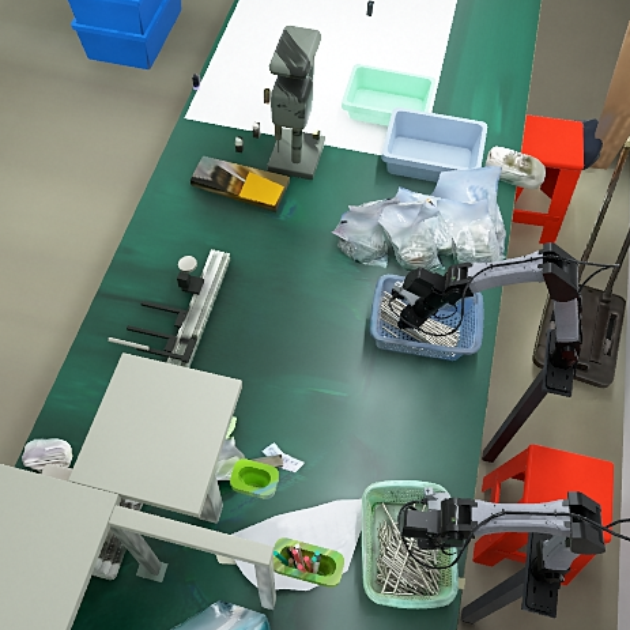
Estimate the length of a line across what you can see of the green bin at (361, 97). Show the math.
Actual size: about 29.6 cm
Opposite edges: (345, 89), (429, 104)
Size in pixels = sqrt((429 - 345)^2 + (104 - 89)^2) = 85 px
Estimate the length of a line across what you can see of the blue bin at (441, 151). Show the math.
Actual size: about 32.0 cm
Opposite edges: (385, 139), (482, 155)
Size in pixels = sqrt((482 - 385)^2 + (155 - 139)^2) = 98 px
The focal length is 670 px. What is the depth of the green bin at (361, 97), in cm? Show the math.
Distance = focal length * actual size / size in pixels = 670 * 29.6 / 85 = 233.3 cm
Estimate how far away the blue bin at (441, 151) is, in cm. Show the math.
Distance = focal length * actual size / size in pixels = 670 * 32.0 / 98 = 218.8 cm
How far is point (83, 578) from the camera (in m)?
1.130
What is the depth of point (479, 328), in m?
1.859
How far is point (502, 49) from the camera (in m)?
2.553
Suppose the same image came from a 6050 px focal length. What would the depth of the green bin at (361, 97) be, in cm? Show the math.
Distance = focal length * actual size / size in pixels = 6050 * 29.6 / 85 = 2106.8 cm
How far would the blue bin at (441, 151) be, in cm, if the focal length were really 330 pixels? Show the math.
Distance = focal length * actual size / size in pixels = 330 * 32.0 / 98 = 107.8 cm
